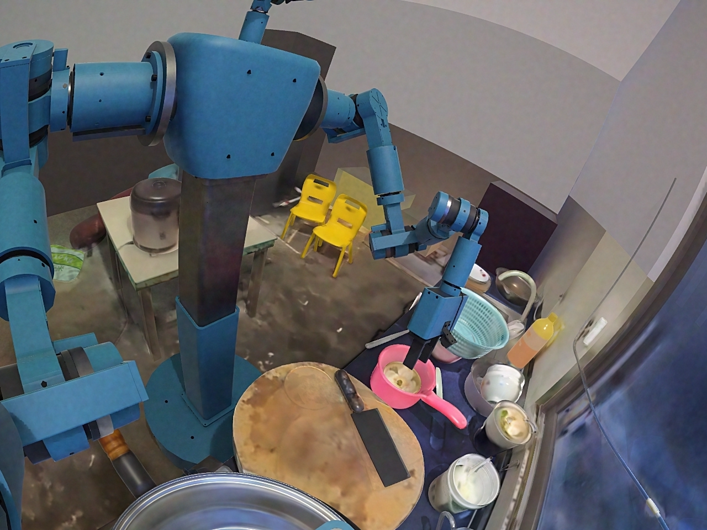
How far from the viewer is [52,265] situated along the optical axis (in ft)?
0.661

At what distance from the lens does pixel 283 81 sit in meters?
0.450

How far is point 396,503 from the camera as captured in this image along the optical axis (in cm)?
48.1

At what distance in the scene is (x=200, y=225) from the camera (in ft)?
1.823

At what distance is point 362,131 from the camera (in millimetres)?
774

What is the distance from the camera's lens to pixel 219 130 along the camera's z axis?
420 millimetres

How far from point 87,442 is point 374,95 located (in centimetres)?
86.0

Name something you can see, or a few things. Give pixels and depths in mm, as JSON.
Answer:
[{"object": "yellow chair", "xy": [331, 235], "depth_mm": 2474}, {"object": "white tub", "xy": [472, 494], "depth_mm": 523}, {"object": "cleaver", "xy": [376, 435], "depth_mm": 605}]

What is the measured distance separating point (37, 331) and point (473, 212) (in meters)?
0.610

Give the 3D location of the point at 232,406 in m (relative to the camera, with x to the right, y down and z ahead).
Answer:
(-0.485, 0.566, 1.074)

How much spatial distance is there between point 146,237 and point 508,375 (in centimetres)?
145.9

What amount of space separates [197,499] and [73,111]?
51.3 centimetres

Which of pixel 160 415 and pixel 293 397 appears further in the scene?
pixel 160 415

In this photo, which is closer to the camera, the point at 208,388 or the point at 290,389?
the point at 290,389

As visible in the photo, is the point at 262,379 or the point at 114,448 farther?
the point at 262,379

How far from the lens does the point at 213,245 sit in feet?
1.970

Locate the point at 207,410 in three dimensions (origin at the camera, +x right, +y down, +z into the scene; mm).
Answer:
(-530, 528, 943)

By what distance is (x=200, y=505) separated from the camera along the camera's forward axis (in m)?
0.249
